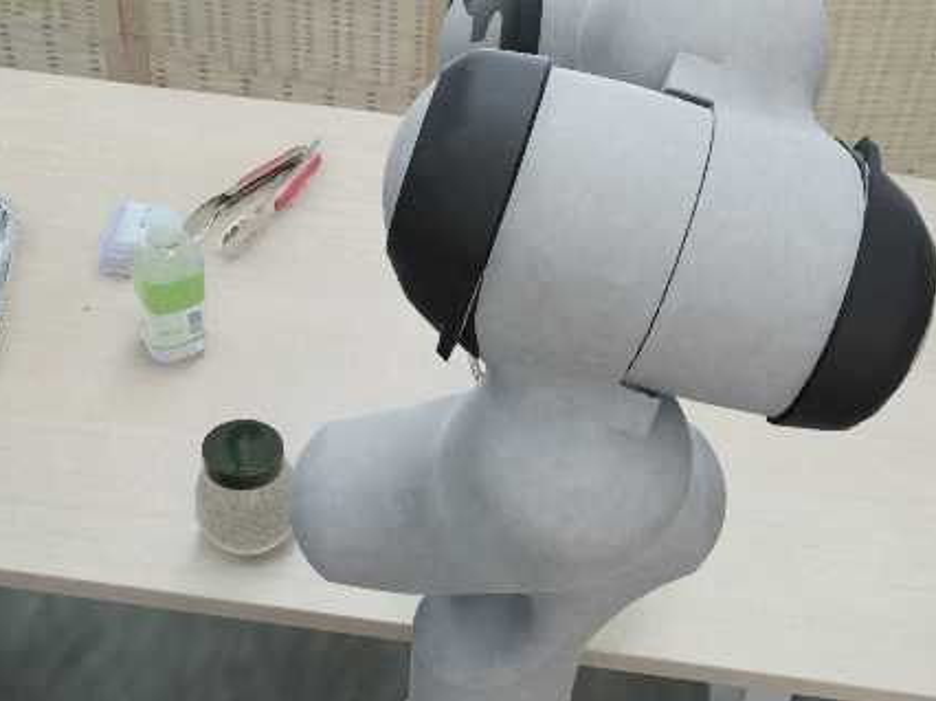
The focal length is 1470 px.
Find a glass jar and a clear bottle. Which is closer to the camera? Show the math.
Glass jar: pixel (249, 513), depth: about 119.8 cm
Clear bottle: pixel (157, 295), depth: about 133.2 cm
Comparison: 119.8 < 133.2
Closer to the camera: glass jar
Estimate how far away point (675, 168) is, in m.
0.527
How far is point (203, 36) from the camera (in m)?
2.255
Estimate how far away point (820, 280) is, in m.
0.535
